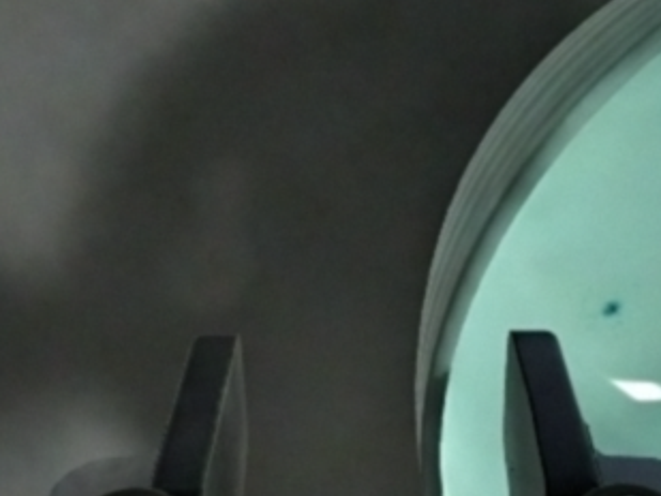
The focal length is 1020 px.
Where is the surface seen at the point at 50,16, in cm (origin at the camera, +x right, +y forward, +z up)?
(-5.1, 18.8, 4.2)

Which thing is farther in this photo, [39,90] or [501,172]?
[39,90]

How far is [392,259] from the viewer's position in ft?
0.709

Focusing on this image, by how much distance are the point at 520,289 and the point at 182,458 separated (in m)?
0.107

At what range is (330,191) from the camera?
0.683 ft

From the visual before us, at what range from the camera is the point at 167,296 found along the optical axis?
0.214 metres

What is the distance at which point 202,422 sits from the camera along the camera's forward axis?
126 mm

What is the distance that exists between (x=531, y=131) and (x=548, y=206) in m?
0.073

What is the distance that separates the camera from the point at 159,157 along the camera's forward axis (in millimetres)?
201

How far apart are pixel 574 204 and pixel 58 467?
4.98 inches

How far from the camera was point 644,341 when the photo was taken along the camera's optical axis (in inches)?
8.77

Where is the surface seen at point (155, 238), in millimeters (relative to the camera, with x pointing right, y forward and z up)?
(-35, 208, 2)

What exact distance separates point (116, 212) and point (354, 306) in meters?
0.054

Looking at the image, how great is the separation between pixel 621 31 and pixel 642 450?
0.120 m

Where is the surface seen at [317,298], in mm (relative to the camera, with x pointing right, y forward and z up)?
(-3, 218, -11)

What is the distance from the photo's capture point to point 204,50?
19.4cm

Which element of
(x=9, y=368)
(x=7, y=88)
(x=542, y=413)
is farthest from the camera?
(x=9, y=368)

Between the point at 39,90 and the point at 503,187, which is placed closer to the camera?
the point at 503,187

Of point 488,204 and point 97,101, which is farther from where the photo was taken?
point 97,101

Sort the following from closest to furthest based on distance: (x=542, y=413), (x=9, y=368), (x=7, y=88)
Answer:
(x=542, y=413) < (x=7, y=88) < (x=9, y=368)

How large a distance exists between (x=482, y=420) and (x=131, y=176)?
84 millimetres

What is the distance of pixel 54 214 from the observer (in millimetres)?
203

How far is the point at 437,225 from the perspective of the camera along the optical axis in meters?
0.214
